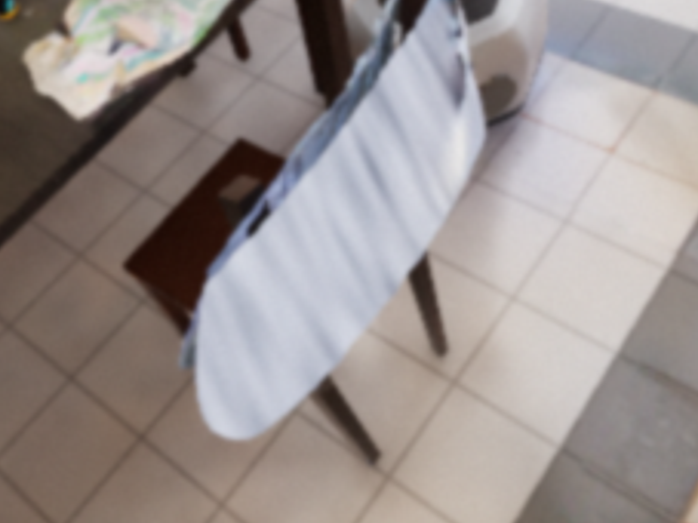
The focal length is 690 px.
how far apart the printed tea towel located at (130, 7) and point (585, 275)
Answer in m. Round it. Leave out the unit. 1.2
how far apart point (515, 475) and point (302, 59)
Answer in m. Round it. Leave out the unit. 1.4
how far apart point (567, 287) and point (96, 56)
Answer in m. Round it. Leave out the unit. 1.2
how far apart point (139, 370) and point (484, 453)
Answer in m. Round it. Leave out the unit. 0.8
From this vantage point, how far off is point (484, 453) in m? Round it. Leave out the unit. 1.5
